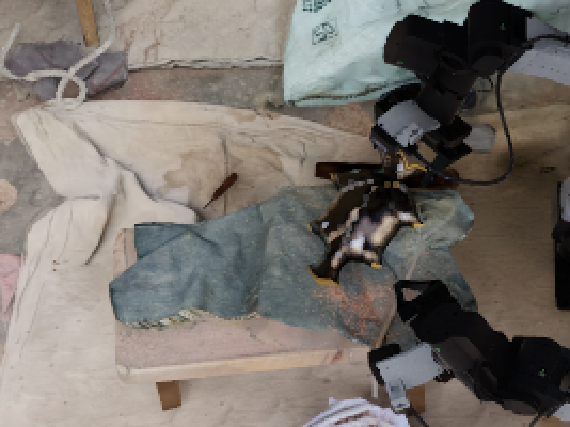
Q: Roughly how far is the low wooden bench @ column 159, row 359 from the shiny black ornament @ column 376, row 197 in the actual scene?
A: 0.36 m
Q: I'd like the distance from the camera to the low wooden bench @ column 159, row 359.
A: 1.99 m
Q: Find the distance between the flat grey scrap @ column 22, row 52 and the camera.
A: 2.54 m
Q: Relative to the camera, is the shiny black ornament @ column 376, row 197 nearer than the point at column 41, row 218?
A: yes
Q: depth from camera for the point at column 500, row 220
A: 2.34 m
Q: Looking at this photo, what's the depth of the point at column 553, row 274?
A: 2.28 m
Q: Judge whether the point at column 233, row 26 lies more than 6 m away from the camera.
A: no
Q: How far does the point at column 3, row 263 lie from the point of view of this shot?
A: 2.34 m
